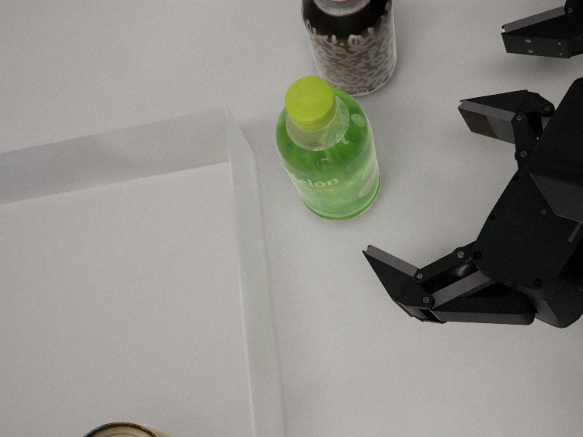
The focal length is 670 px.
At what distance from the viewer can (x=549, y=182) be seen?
23.7 cm

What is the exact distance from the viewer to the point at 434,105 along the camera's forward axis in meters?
0.54

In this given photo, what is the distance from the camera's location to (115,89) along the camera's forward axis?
1.958ft

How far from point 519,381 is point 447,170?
16.5 cm

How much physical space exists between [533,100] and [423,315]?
0.14m

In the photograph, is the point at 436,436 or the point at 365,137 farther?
the point at 436,436

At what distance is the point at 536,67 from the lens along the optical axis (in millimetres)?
529

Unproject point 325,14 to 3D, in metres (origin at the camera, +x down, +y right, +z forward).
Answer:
(-0.140, 0.023, 0.457)

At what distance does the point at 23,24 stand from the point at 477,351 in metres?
0.51

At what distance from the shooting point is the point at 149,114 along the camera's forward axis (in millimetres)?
583

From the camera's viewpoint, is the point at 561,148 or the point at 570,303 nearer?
the point at 561,148

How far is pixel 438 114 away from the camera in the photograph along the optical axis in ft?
1.75

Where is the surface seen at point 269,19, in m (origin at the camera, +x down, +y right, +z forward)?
(-0.175, -0.019, 0.587)

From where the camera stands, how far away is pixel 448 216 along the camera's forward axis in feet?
1.67

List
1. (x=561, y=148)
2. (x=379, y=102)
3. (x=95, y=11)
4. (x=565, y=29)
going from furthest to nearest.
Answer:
1. (x=95, y=11)
2. (x=379, y=102)
3. (x=565, y=29)
4. (x=561, y=148)

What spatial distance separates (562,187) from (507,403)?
27.4 centimetres

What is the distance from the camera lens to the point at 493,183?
50.9 centimetres
